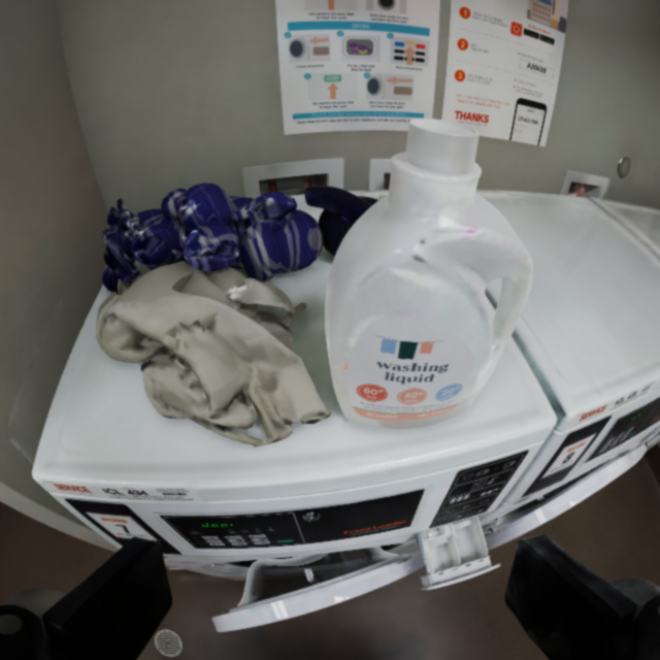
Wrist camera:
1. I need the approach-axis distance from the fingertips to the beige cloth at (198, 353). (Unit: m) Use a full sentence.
Counting only the direction the gripper points, the beige cloth at (198, 353) is ahead of the jaw tips by 0.249 meters.
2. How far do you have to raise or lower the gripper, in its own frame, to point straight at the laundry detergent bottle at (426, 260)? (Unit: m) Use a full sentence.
The gripper's vertical error to the laundry detergent bottle at (426, 260), expressed in its own frame, is 0.115 meters up.
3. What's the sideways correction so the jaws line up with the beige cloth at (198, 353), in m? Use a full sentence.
The lateral move that lines the hand up with the beige cloth at (198, 353) is 0.136 meters to the left.
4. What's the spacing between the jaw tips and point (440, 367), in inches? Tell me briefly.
Straight-line range from the fingertips to point (440, 367): 8.8 inches.
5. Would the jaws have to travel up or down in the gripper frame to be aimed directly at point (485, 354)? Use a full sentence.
In gripper coordinates, the vertical direction toward point (485, 354) is up.
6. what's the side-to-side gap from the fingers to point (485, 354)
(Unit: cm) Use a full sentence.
The off-center distance of point (485, 354) from the gripper centerline is 13.4 centimeters to the right.
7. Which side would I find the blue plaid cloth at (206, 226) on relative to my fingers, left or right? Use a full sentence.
Measured against the claw, the blue plaid cloth at (206, 226) lies left.
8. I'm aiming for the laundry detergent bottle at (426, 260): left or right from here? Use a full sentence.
Relative to my fingers, the laundry detergent bottle at (426, 260) is on my right.
